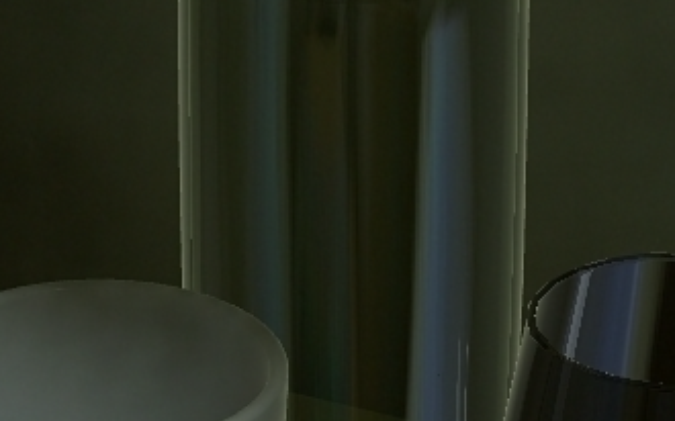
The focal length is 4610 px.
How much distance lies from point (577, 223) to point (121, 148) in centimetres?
12.5

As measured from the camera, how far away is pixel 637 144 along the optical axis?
1086 millimetres

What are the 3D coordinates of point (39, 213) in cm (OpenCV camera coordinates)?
(-7.6, 0.1, 117.4)

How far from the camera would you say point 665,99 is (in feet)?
3.535

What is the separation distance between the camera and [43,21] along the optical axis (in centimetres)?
115.1

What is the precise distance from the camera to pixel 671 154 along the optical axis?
108.2cm

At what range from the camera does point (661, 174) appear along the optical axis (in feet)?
3.562

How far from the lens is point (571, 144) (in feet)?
3.589

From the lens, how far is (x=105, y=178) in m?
1.161

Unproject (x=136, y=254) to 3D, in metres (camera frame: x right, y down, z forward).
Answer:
(-0.051, 0.011, 1.165)

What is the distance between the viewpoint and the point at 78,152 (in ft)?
3.810

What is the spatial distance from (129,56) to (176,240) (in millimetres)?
49

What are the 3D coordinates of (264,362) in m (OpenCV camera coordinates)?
(-0.015, 0.032, 0.959)

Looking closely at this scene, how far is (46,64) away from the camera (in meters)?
1.156
